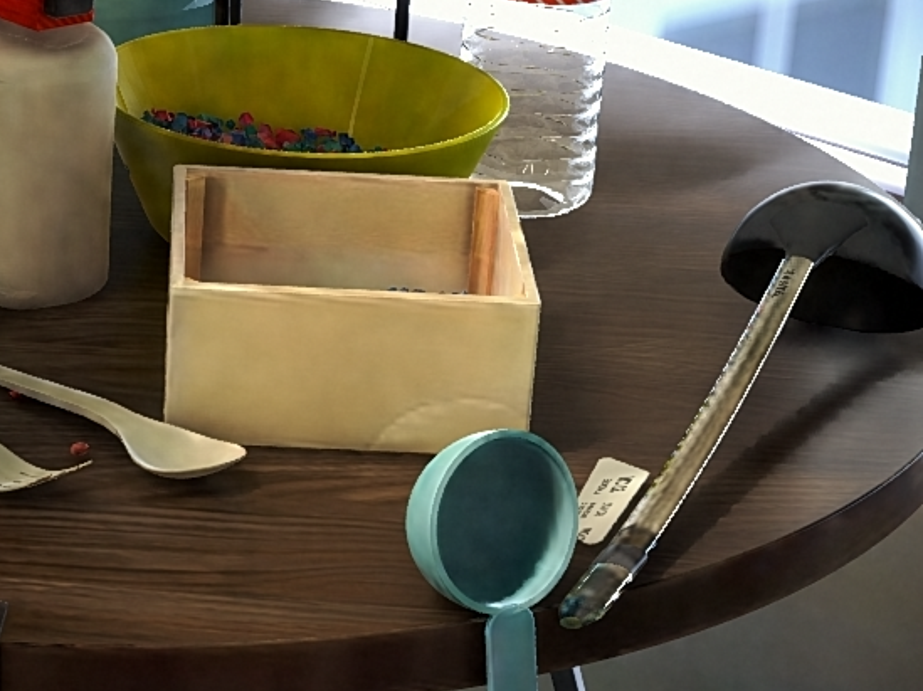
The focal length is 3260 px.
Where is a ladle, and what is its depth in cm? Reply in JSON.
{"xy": [779, 258], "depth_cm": 133.2}
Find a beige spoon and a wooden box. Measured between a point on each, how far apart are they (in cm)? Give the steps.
Beige spoon: pixel (143, 446), depth ≈ 116.3 cm
Wooden box: pixel (382, 360), depth ≈ 117.1 cm
Difference in the image plane ≈ 9.0 cm
Depth difference = 117.1 - 116.3 = 0.8 cm
Distance = sqrt(difference in the image plane^2 + depth difference^2) = sqrt(9.0^2 + 0.8^2) = 9.0 cm
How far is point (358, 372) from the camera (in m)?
1.172
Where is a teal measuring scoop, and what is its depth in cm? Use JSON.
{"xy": [522, 537], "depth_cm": 109.3}
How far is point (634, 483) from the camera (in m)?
1.162
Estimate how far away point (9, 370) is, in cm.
122.2
